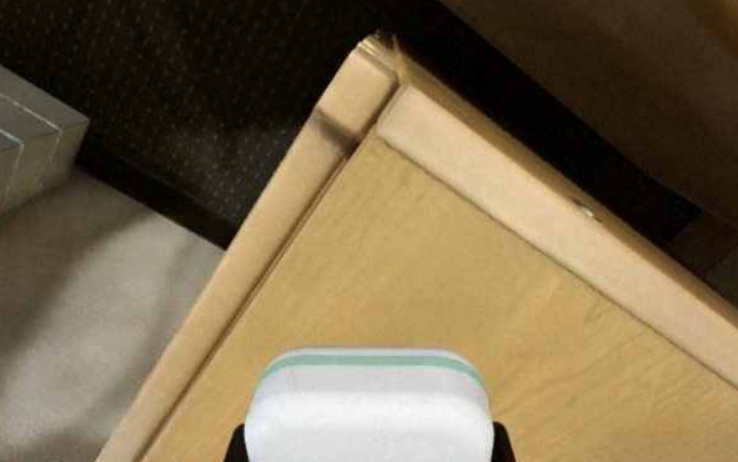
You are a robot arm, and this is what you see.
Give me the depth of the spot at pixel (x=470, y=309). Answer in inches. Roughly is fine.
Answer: Around 7 inches.
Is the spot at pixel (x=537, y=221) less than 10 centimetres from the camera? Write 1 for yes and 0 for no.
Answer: 0
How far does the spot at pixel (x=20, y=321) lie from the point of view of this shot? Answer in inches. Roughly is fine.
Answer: Around 21 inches.
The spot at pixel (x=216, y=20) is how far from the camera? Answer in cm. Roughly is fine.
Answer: Around 79 centimetres.
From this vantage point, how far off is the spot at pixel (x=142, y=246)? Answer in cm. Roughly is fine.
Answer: Around 74 centimetres.
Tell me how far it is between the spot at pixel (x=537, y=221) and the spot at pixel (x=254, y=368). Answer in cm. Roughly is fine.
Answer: Around 12 centimetres.
